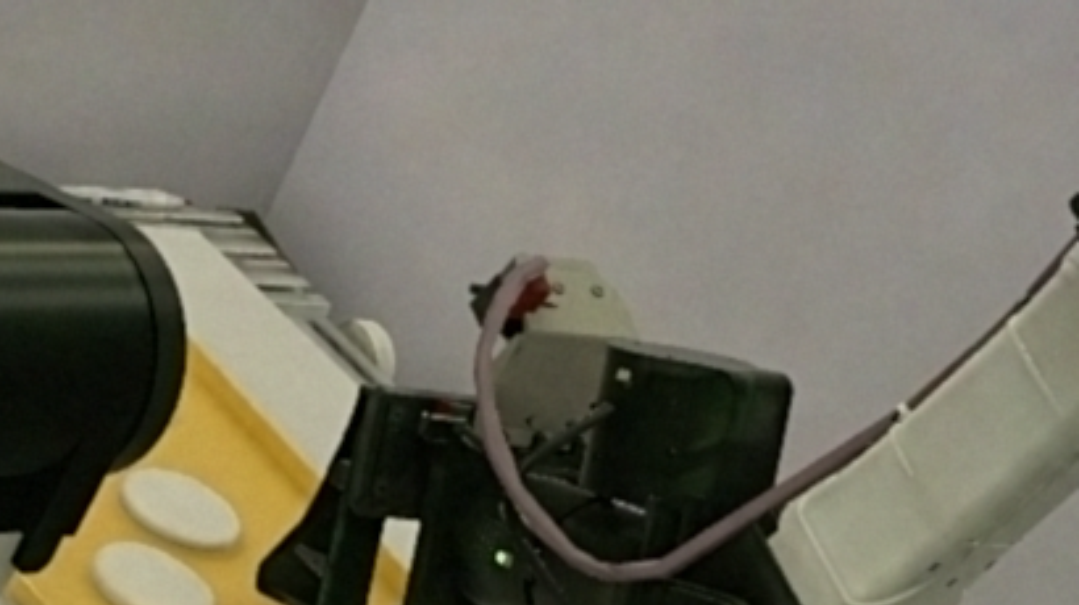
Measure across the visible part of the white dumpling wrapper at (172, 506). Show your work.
True span ≈ 5.4 cm
Endpoints: (123, 482), (236, 538)
Span in pixels = √((236 − 123)² + (538 − 482)²) = 126 px
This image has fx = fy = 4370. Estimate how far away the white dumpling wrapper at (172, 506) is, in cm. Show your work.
Distance from the camera = focal length × true span / span in pixels = 4370 × 5.4 / 126 = 187.3 cm
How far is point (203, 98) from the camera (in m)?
2.175
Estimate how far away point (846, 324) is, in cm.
198.8
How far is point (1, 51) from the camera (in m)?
2.074
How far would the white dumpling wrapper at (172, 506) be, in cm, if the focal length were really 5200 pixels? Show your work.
Distance from the camera = focal length × true span / span in pixels = 5200 × 5.4 / 126 = 222.9 cm
